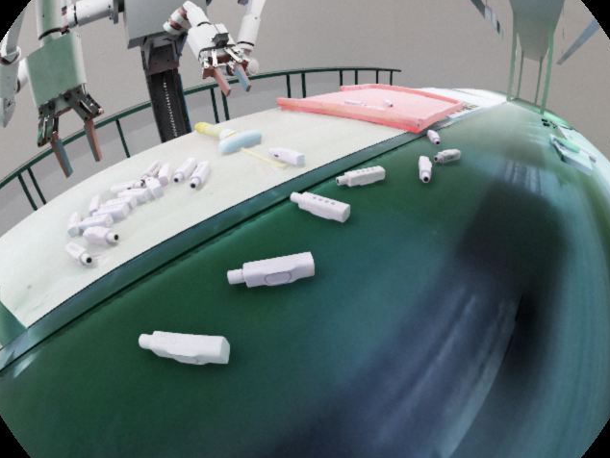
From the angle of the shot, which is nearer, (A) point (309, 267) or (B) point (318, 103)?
(A) point (309, 267)

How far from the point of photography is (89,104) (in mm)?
213

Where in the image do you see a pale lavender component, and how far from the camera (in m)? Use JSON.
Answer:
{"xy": [290, 158], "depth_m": 0.286}

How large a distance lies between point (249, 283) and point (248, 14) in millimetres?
957

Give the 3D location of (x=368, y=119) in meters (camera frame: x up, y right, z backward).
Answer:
(0.216, 0.124, -0.445)

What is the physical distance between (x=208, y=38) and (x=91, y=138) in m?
0.314

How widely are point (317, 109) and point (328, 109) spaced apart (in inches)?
1.28

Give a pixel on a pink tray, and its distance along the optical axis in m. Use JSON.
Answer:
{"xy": [411, 114], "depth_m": 0.464}

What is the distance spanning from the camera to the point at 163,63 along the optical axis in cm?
70.4

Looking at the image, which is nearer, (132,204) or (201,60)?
(132,204)

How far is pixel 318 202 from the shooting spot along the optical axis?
211 millimetres

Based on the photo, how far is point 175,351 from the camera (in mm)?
107

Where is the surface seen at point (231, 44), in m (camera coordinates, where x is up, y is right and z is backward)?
(0.387, -0.155, -0.402)

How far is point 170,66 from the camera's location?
731 mm

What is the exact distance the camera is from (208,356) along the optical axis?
0.108m

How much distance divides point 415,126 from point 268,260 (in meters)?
0.371

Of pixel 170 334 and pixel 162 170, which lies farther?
pixel 162 170

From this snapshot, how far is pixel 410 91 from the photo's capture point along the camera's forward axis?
75.5 centimetres

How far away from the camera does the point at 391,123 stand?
416 millimetres
